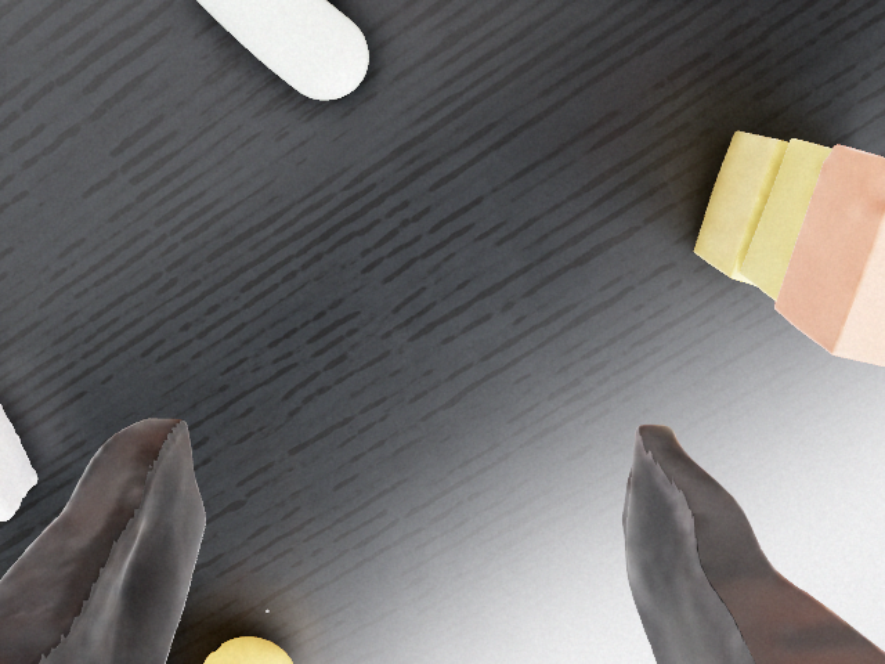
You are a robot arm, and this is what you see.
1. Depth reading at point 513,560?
approx. 30 cm
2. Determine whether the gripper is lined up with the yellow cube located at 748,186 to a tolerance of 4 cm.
no
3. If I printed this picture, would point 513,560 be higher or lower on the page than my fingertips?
lower
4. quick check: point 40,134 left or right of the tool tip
left
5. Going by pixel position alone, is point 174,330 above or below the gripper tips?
above
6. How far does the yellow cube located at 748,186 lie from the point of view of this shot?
approx. 24 cm
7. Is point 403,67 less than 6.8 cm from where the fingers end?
no
